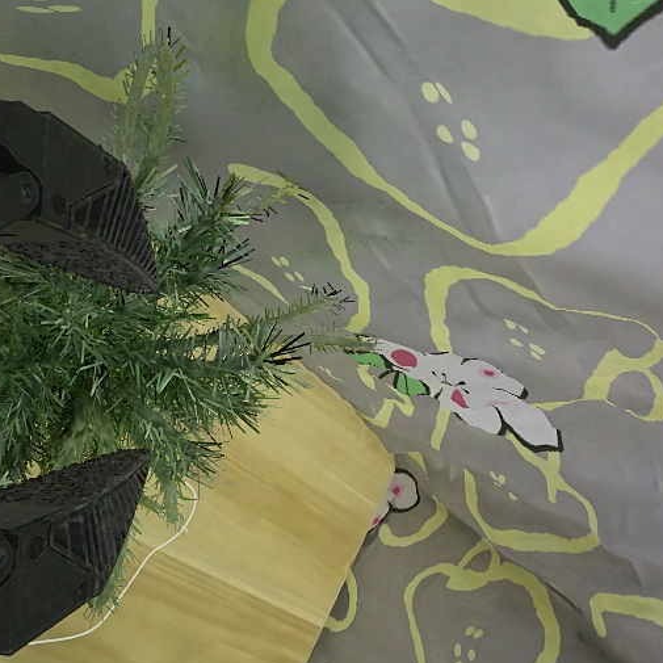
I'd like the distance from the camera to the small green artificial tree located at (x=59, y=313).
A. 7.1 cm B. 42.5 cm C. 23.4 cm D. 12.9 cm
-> C.
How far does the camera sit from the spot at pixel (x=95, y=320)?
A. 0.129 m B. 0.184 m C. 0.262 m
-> C.
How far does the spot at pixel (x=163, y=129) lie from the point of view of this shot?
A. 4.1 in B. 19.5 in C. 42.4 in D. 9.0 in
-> D.
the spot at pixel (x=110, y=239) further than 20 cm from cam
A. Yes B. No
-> B.
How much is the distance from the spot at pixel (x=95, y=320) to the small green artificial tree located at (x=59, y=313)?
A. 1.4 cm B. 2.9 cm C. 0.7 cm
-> B.
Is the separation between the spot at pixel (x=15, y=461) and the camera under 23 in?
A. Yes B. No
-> A.
